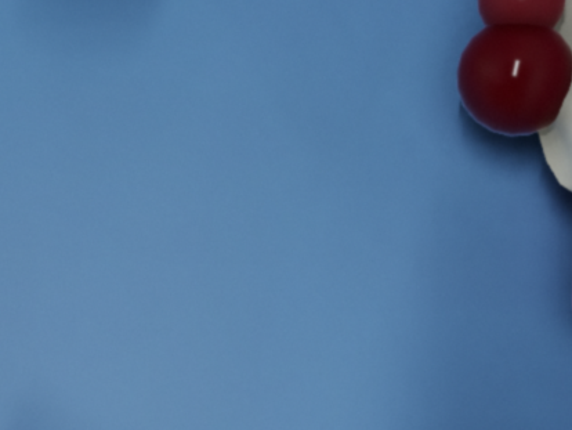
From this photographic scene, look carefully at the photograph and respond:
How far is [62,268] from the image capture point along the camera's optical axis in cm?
18.2

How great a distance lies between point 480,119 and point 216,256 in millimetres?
35

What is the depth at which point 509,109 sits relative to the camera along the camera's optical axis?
0.173 metres

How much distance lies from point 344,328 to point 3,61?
0.053 meters

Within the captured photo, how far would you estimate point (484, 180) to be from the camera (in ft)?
0.617

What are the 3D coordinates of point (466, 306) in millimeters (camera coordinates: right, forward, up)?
(21, 184, -11)

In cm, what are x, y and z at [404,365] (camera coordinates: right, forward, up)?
(1.4, 18.1, -1.8)

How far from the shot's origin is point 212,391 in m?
0.179

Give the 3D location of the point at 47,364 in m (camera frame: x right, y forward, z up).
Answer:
(-0.028, 0.179, -0.017)

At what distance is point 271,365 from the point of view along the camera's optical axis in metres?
0.180

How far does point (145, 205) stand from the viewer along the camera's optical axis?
7.28 inches

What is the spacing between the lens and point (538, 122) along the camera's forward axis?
175mm

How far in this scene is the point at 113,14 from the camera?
0.191m

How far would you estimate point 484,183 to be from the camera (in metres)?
0.188
